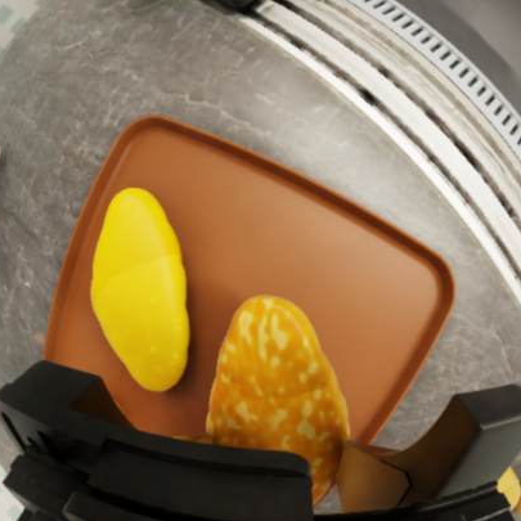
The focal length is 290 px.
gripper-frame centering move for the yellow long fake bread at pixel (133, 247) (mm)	left: 82, up: 98
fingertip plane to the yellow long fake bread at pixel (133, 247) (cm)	4
